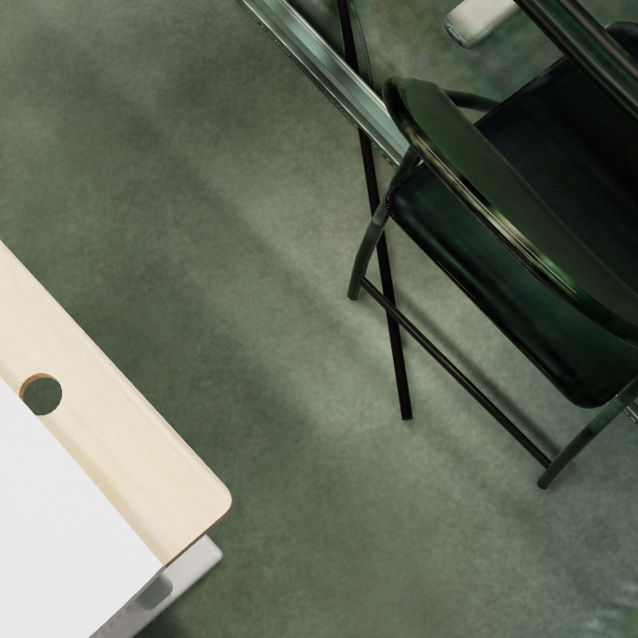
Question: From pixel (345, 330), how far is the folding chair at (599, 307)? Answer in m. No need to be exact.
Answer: 0.8

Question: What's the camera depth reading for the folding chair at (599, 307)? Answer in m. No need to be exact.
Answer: 1.5

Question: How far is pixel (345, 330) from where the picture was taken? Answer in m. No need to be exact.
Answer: 2.3

